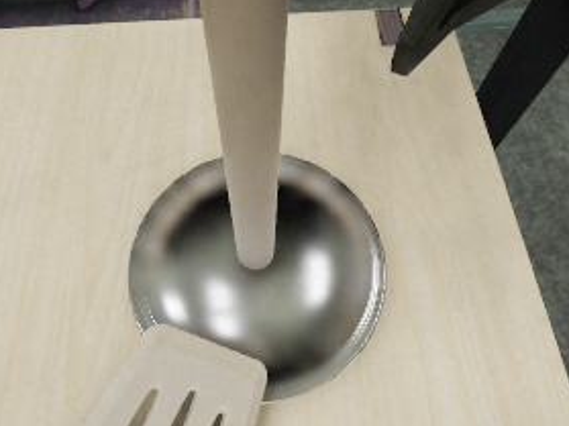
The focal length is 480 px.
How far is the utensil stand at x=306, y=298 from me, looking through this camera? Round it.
0.26 metres.

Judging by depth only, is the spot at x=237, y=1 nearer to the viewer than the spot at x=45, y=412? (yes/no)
Yes.

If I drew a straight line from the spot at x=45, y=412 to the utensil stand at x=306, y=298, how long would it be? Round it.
0.15 metres.

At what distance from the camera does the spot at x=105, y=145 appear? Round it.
0.32 metres.

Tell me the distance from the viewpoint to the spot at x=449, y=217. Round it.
0.30 metres.

